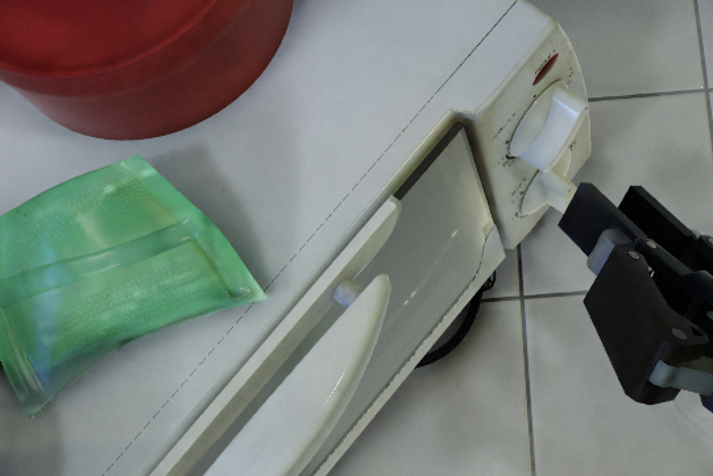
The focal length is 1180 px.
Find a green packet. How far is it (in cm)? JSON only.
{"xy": [144, 267], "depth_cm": 41.5}
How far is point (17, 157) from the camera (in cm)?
45.9
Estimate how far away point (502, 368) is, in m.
0.622
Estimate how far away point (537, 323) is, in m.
0.628
